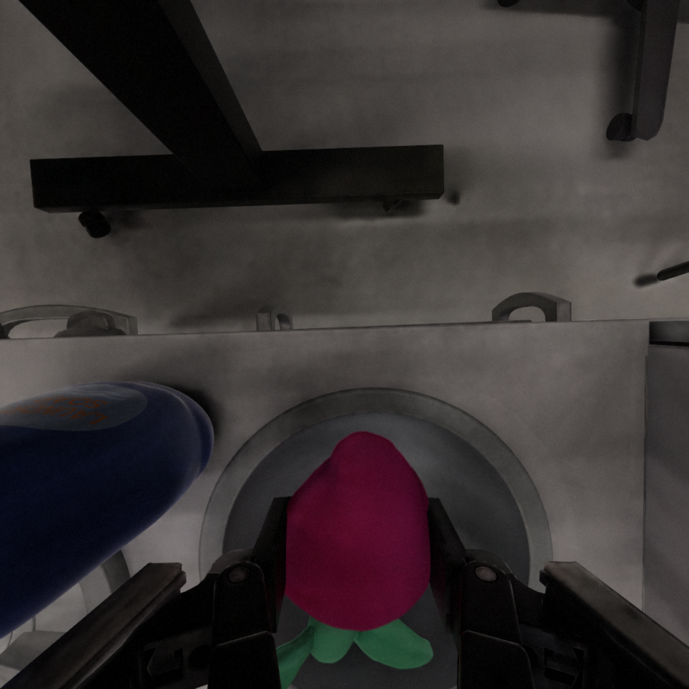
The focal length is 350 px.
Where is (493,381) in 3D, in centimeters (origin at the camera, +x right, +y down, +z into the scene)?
(6.8, 1.7, 15.9)

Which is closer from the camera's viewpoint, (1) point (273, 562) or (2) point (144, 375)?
(1) point (273, 562)

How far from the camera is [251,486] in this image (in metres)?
0.180

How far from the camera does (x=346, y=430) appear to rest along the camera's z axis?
0.681 feet

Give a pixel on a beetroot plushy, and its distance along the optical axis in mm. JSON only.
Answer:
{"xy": [354, 557], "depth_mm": 108}

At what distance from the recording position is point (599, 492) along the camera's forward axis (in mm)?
162

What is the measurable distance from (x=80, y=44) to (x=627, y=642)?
0.391m

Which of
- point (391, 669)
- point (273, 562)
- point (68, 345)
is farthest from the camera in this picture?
point (391, 669)

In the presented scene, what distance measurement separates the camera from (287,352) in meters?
0.158

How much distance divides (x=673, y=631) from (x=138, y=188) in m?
0.664

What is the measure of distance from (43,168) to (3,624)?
64.4 centimetres

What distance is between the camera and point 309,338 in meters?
0.158

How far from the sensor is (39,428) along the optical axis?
9.3cm

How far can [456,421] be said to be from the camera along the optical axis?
6.22 inches

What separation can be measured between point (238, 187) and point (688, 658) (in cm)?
54.8

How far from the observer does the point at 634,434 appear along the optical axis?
16.0 cm

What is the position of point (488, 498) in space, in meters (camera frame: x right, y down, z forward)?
(0.078, 0.083, 0.187)

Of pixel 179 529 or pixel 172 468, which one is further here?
pixel 179 529
